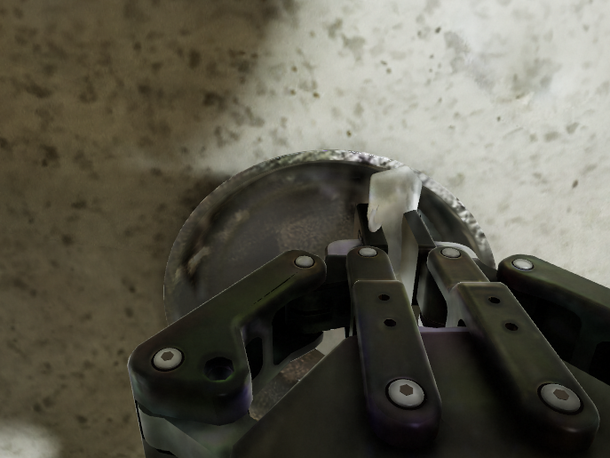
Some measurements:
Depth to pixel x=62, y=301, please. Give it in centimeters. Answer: roughly 21.4 cm
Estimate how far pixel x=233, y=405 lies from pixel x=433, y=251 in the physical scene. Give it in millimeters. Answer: roughly 73 mm
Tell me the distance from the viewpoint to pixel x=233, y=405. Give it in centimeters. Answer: roughly 8.5 cm
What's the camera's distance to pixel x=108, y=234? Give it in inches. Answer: roughly 7.8 in
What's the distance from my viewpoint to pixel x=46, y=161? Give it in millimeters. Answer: roughly 185 mm
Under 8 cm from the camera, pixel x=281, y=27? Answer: nope
